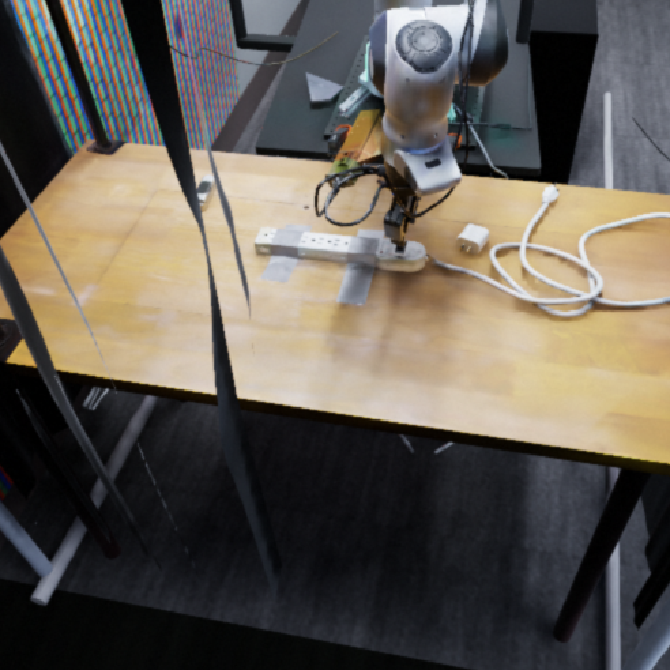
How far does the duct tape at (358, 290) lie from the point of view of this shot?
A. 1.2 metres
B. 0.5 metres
A.
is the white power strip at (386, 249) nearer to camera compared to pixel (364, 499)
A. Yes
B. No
A.
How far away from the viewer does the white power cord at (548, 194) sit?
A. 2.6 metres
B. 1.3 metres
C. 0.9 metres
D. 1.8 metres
B.
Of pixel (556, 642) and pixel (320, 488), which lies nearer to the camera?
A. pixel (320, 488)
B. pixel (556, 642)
B.
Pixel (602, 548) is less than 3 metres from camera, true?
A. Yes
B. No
A.
